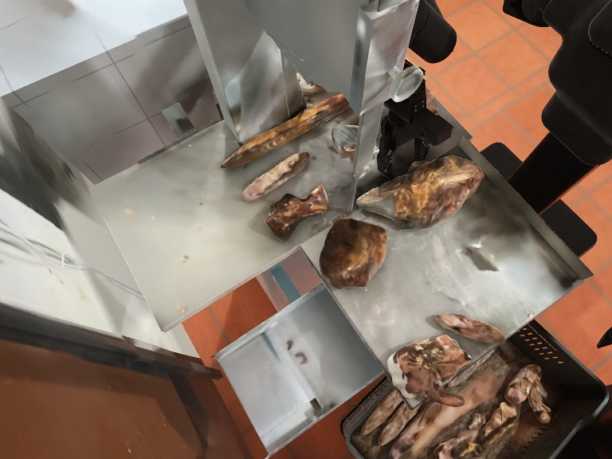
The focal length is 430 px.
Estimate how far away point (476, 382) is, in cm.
129.3
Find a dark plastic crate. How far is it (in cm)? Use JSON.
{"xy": [586, 390], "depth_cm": 119.9}
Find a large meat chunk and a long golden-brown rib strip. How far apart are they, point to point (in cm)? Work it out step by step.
Large meat chunk: pixel (430, 197), depth ~ 93.4 cm
Long golden-brown rib strip: pixel (268, 142), depth ~ 105.5 cm
Difference across the image ~ 38.5 cm
Depth difference = 105.5 - 93.4 = 12.1 cm
Straight-line distance = sqrt(difference across the image**2 + depth difference**2) = sqrt(38.5**2 + 12.1**2) = 40.4 cm
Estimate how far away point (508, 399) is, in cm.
125.3
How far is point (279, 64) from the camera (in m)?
0.928
